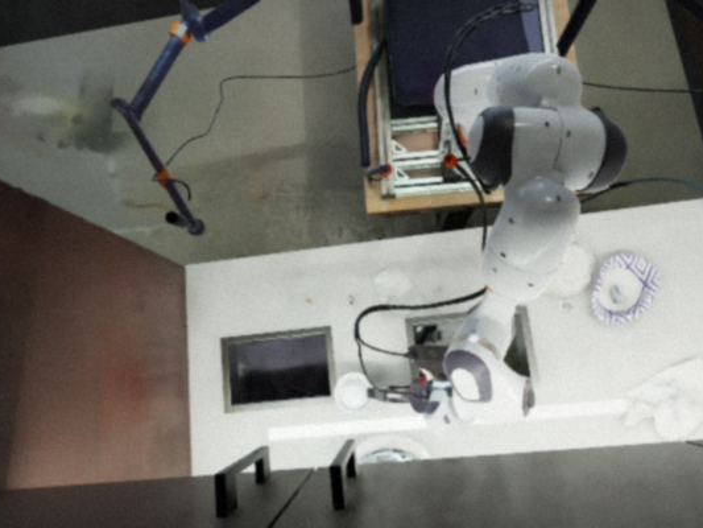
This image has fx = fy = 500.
<question>Which is the far one, the point at [228, 93] or the large white crumpled paper at [679, 391]? Format: JSON</question>
<answer>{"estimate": "point at [228, 93]"}</answer>
<question>From the camera's point of view, which is nearer: the point at [252, 79] or the purple patterned paper bowl at [636, 273]? Format: JSON</question>
<answer>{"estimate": "purple patterned paper bowl at [636, 273]"}</answer>
<question>Let me know whether the point at [178, 485] is farther from the camera than 1 m. Format: JSON</question>
<answer>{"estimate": false}</answer>
<question>Would you say the point at [321, 45] or the point at [541, 235] is farther from the camera? Format: JSON</question>
<answer>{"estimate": "point at [321, 45]"}</answer>
<question>Which of the point at [265, 379] and the point at [594, 413] is the camera farther from? Format: JSON</question>
<answer>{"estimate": "point at [265, 379]"}</answer>
